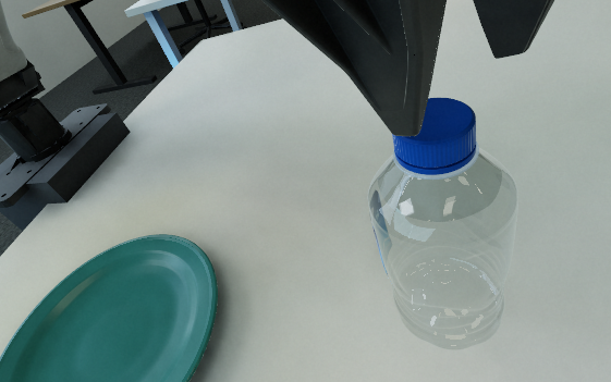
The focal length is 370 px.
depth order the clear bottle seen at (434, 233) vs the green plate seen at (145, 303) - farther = the green plate
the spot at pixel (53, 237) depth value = 38.7 cm
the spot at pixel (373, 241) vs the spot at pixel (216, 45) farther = the spot at pixel (216, 45)
